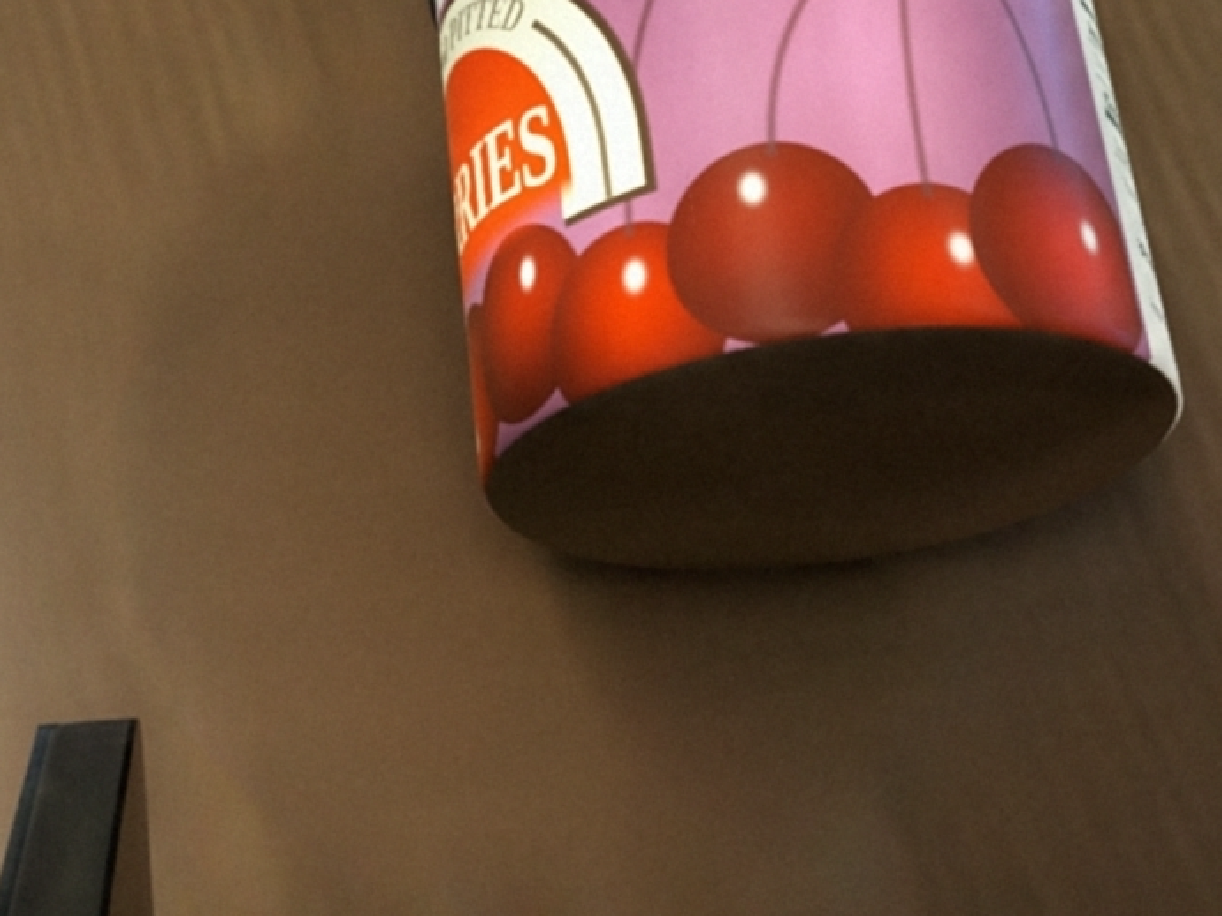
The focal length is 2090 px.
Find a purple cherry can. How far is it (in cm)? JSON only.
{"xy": [849, 53], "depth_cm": 17.6}
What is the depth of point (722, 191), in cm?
17.4
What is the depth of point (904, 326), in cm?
16.6
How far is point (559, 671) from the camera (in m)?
0.22
